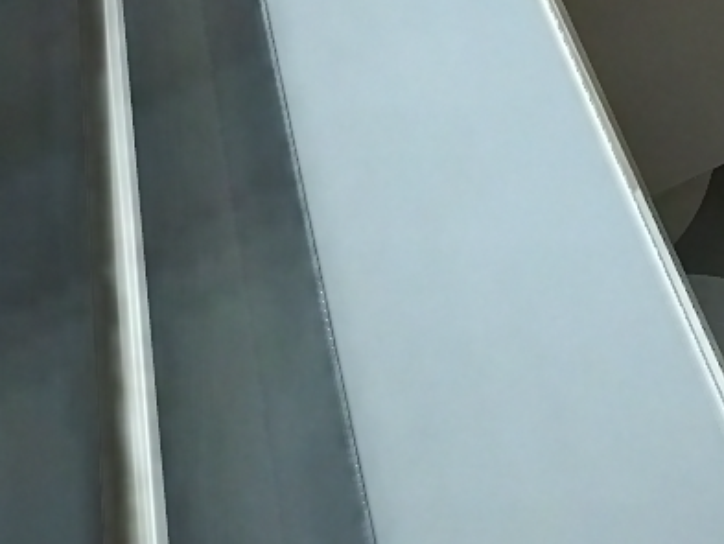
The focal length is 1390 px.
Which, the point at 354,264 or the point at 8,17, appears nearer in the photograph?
the point at 354,264

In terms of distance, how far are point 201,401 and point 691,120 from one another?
25.95 inches

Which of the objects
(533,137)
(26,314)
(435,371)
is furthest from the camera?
(26,314)

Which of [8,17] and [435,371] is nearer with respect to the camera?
[435,371]

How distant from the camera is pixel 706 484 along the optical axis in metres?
0.251

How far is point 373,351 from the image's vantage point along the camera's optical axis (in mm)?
304

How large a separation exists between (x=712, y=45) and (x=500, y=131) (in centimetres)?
58.1

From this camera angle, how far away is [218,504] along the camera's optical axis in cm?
29.5

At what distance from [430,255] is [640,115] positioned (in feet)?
2.023

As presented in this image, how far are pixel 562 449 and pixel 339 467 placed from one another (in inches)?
1.87

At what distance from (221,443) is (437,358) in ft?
0.169

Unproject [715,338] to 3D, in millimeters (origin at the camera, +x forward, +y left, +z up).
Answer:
(866, -219, -41)

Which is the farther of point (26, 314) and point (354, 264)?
point (26, 314)

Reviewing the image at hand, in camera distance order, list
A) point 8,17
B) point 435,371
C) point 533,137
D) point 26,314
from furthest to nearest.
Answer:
point 8,17, point 26,314, point 533,137, point 435,371

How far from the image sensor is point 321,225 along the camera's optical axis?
0.335m

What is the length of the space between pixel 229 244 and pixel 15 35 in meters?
0.148

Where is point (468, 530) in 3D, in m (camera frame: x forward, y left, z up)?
(0.267, -0.020, -0.050)

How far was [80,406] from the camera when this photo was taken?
331 mm

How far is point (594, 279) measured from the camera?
0.950 feet

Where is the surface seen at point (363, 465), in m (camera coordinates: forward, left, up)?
(0.287, 0.000, -0.040)

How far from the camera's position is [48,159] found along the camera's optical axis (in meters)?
0.398

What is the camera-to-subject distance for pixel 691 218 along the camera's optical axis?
0.929 m

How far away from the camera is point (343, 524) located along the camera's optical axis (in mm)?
278
